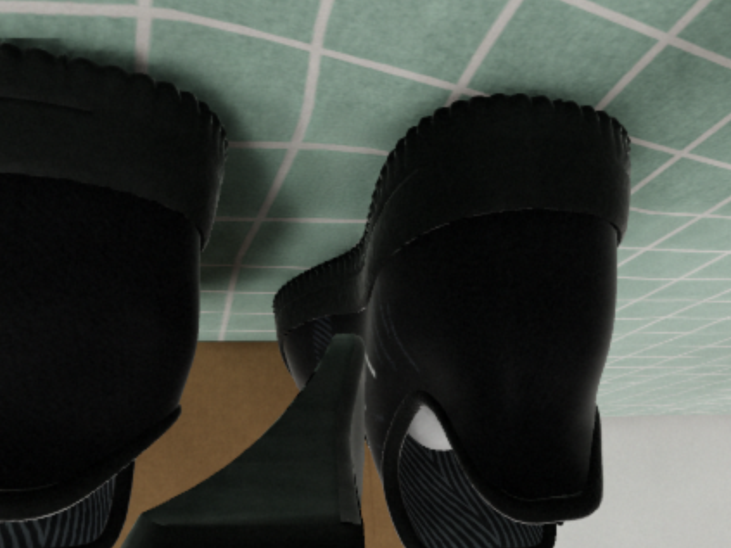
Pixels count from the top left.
- From where this photo was taken, how far away is the black shoe at pixel <469, 232>?
- Approximately 187 millimeters.
- Which is farther out, the surface at <576, 199> or the surface at <35, 408>?
- The farther one is the surface at <576, 199>.
- Which sits closer to the camera, the surface at <266, 152> or the surface at <127, 318>, in this frame?
- The surface at <127, 318>, it seems.
- I want to know how far the surface at <334, 268> is from the camera.
- Close to 297 millimeters.
- Check: the surface at <11, 370> nearer than 80 millimeters to camera? (Y/N)
- N
- is the camera less than 80 millimeters away from the surface at <564, 182>
(Y/N)
- N
